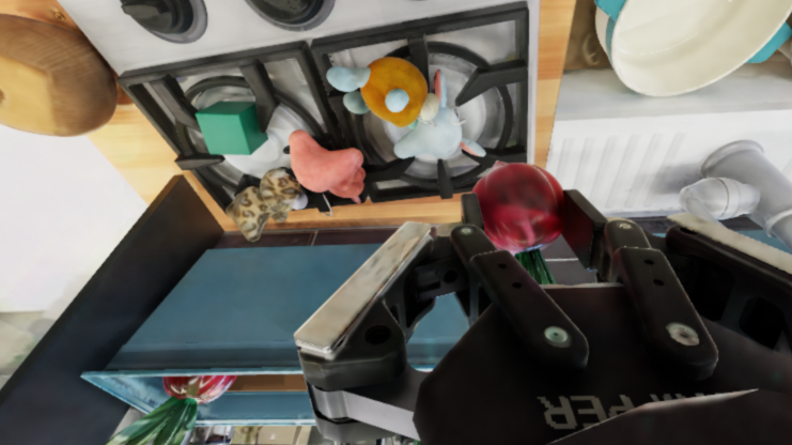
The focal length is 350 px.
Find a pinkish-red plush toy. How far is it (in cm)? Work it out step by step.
Location: (327, 168)
Endpoints: (289, 154), (363, 179)
Span in pixels = √((363 − 289)² + (179 − 154)²) = 78 px
True span ≈ 5.2 cm
Depth = focal length × true span ÷ span in pixels = 350 × 5.2 ÷ 78 = 23.3 cm
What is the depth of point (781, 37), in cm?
27.1
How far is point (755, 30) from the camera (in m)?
0.28
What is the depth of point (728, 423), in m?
0.03
